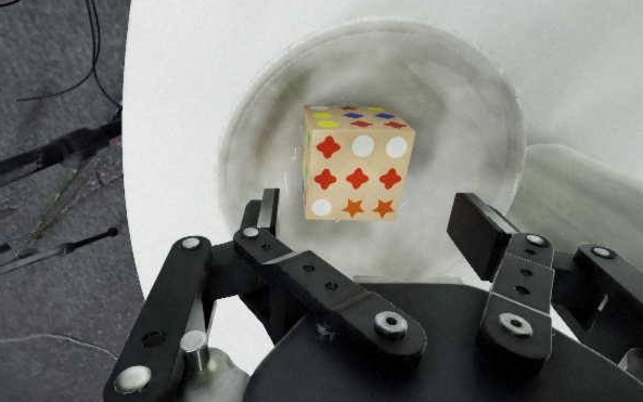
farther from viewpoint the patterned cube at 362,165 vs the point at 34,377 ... the point at 34,377
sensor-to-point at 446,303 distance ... 90mm
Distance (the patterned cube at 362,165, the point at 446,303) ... 108mm
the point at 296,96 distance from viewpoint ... 215mm
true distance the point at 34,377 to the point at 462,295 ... 1908mm
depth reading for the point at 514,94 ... 161mm
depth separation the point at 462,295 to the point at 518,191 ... 135mm
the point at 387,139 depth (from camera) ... 183mm
